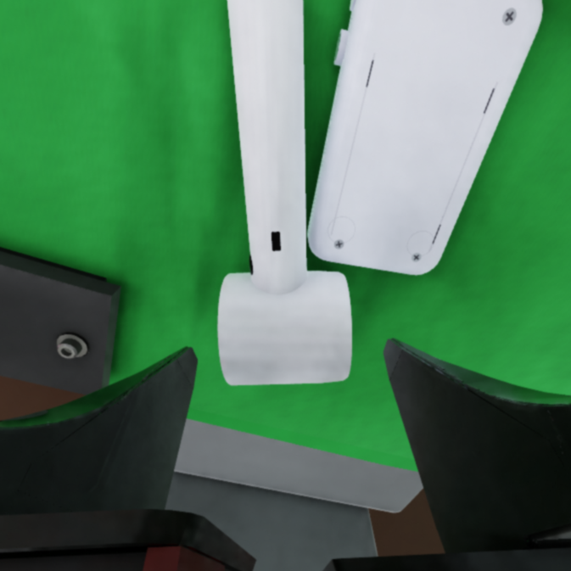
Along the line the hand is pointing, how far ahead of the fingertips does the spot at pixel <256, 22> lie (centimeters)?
About 4.5 cm along the axis.
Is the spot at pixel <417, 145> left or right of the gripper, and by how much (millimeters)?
52 mm to the right or so.
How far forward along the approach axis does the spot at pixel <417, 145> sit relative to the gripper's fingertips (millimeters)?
It's 45 mm.
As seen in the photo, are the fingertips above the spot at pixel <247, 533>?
Yes.
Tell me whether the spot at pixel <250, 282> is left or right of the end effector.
My answer: left.
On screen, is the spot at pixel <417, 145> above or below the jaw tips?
In the shot, the spot at pixel <417, 145> is above the jaw tips.
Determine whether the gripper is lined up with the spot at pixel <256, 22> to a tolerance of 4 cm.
No
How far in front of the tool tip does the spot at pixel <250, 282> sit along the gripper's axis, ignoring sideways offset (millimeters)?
Still 18 mm.
